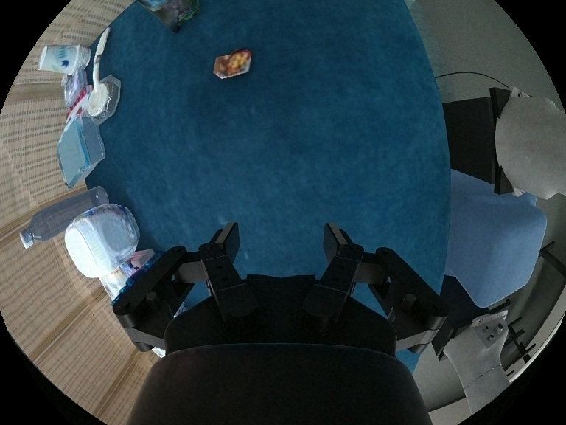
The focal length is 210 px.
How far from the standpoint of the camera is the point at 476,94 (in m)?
0.666

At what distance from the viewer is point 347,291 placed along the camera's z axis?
0.070 meters

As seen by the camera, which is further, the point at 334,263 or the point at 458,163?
the point at 458,163

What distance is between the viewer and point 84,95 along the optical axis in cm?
23.3

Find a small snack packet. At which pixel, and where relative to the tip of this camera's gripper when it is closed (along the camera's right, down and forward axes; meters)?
(225,66), offset (-0.067, -0.191, 0.040)

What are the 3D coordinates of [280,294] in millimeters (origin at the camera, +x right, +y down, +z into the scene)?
(-1, 32, 78)

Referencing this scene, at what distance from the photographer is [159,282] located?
0.257 feet

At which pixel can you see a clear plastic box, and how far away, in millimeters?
[93,142], 253 millimeters

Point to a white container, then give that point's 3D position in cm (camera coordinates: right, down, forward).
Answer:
(93, 256), at (-29.8, 6.9, 22.3)

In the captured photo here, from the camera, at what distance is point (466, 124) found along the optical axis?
24.3 centimetres

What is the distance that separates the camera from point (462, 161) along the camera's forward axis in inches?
11.21

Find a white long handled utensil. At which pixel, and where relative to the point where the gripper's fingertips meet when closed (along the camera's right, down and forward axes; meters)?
(99,111), offset (-0.315, -0.190, 0.068)

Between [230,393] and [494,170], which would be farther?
[494,170]

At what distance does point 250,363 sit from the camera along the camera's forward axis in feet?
0.082

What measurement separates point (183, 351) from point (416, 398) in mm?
45

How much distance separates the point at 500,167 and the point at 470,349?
0.413 metres

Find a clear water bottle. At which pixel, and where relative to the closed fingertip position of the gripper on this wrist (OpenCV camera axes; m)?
(60, 214), offset (-0.382, -0.014, 0.049)

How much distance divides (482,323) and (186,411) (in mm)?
640

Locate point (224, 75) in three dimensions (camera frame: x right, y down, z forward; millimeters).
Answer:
(-71, -167, 207)

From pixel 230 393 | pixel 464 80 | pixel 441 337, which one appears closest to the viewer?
pixel 230 393

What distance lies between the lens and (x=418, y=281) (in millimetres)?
77

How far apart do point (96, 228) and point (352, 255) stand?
351mm
